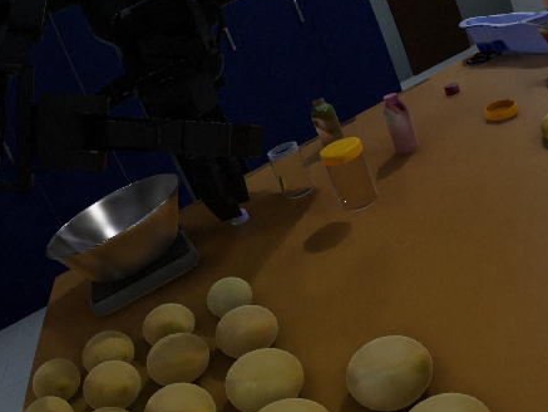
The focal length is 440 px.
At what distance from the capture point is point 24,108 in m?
0.290

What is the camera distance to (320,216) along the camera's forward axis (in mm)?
479

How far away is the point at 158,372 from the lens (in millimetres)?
306

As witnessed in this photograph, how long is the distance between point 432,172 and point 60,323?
47.4 centimetres

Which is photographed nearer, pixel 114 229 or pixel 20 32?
pixel 20 32

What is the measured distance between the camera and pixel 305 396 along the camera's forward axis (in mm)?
262

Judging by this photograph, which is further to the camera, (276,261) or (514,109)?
(514,109)

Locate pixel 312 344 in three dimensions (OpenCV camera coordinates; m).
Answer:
(0.027, 0.099, 0.303)

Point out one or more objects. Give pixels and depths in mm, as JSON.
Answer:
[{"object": "small metal bowl", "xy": [100, 229], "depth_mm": 584}, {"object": "clear jar", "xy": [289, 168], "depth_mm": 532}]

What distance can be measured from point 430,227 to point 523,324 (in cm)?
14.8

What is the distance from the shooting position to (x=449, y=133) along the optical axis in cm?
52.7

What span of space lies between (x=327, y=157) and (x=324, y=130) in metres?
0.237

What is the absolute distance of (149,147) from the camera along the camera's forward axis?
0.306 metres

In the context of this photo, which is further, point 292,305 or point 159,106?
point 159,106

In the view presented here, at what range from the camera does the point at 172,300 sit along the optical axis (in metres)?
0.442

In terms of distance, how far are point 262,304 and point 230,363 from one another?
0.226 feet

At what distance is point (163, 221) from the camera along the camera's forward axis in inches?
18.82

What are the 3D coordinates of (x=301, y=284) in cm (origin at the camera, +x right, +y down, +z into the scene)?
(2.4, 6.8, 37.8)
